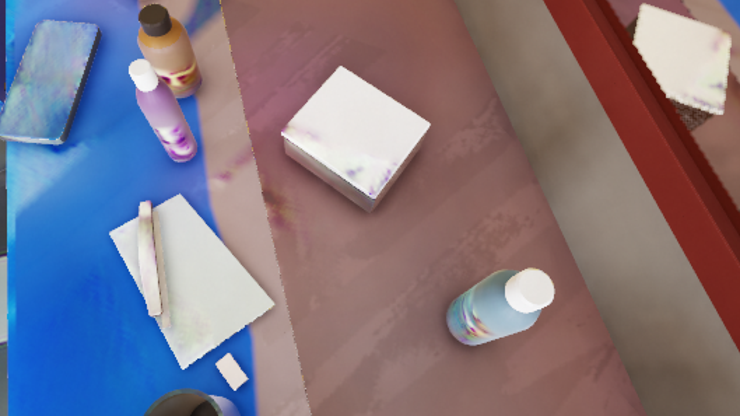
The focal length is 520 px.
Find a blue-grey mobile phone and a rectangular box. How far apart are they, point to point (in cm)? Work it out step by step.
Blue-grey mobile phone: at (58, 56), depth ≈ 59.9 cm
Rectangular box: at (329, 142), depth ≈ 51.9 cm
Gap in the image plane ≈ 33.0 cm
Depth gap = 59.9 - 51.9 = 8.0 cm
Straight-line distance = √(gap in the image plane² + depth gap²) = √(33.0² + 8.0²) = 34.0 cm
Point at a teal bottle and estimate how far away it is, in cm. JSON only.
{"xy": [494, 313], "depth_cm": 38.2}
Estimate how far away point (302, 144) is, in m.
0.516
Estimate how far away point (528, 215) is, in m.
0.554
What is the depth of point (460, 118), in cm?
60.2
